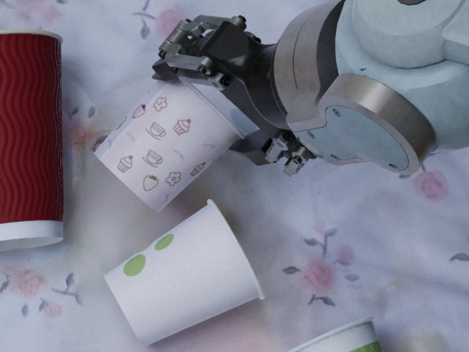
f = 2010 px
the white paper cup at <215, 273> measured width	6 centimetres.
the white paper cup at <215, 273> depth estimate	122 centimetres.
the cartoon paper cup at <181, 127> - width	7 centimetres.
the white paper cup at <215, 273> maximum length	8 centimetres.
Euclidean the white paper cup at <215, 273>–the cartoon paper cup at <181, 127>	9 centimetres.
